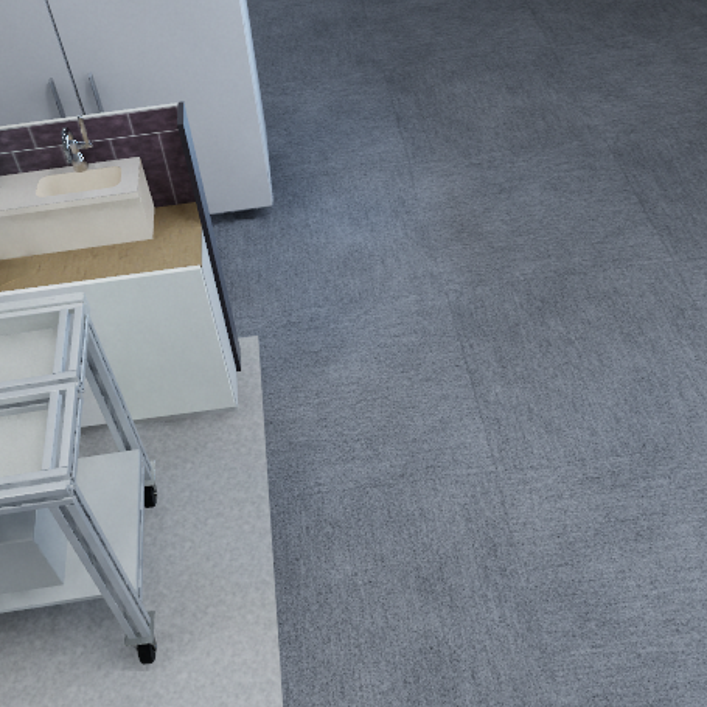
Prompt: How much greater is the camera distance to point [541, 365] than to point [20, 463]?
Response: Estimated 0.79 meters.

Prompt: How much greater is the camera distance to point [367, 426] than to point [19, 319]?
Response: Estimated 0.50 meters.

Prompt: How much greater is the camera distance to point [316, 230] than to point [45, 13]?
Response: Estimated 0.43 meters.

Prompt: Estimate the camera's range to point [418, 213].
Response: Roughly 2.45 meters from the viewpoint.

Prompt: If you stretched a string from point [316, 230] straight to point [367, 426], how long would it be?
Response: Best guess: 0.76 meters.

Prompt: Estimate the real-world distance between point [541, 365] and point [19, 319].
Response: Looks like 1.19 meters.

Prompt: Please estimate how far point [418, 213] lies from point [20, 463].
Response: Straight line: 1.53 meters.

